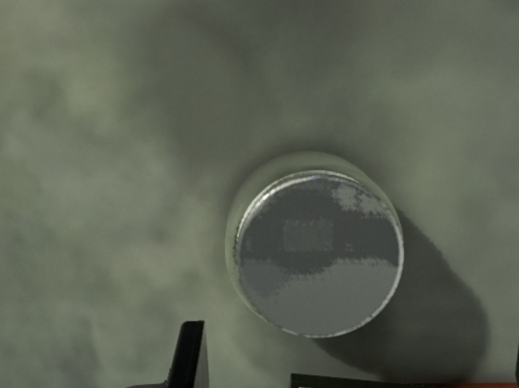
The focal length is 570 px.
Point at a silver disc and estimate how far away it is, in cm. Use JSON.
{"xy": [343, 279], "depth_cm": 21.3}
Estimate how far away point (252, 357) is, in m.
0.29
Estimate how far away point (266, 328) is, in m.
0.29
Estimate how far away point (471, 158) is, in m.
0.27
